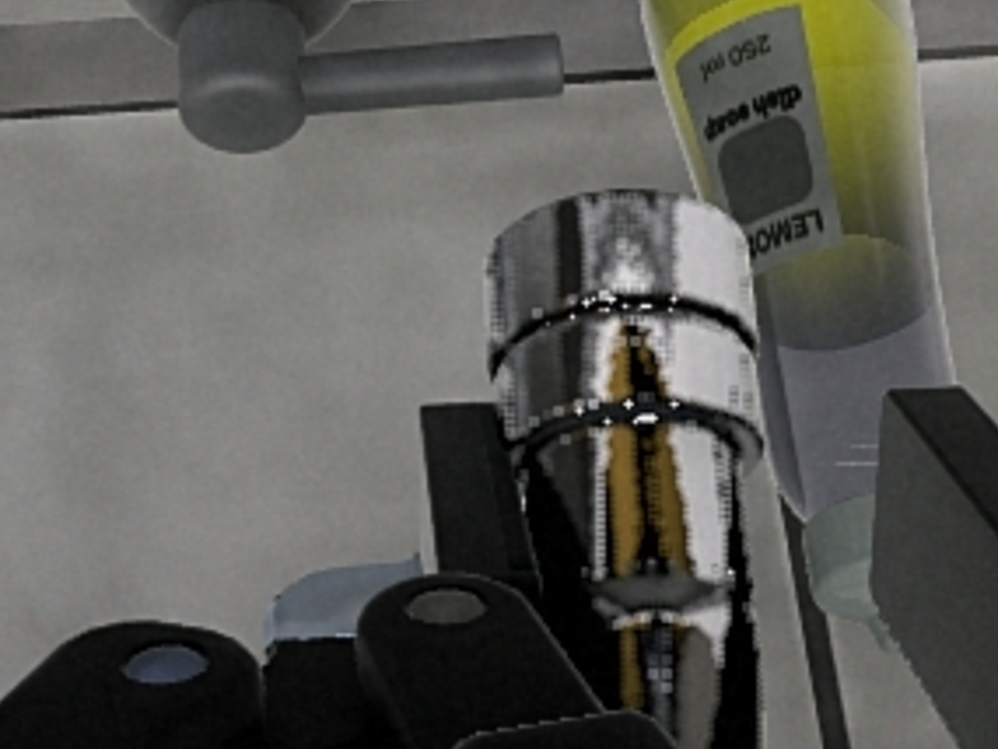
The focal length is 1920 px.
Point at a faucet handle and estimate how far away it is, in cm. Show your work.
Position in the image: (274, 92)
Edge pixels: (179, 68), (563, 68)
Size in pixels = 563 - 179 = 384 px
Actual size ≈ 6.9 cm
Distance = focal length · actual size / size in pixels = 1920 · 6.9 / 384 = 34.5 cm
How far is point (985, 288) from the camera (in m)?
0.421
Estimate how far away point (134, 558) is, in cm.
39.4
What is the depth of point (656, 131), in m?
0.443
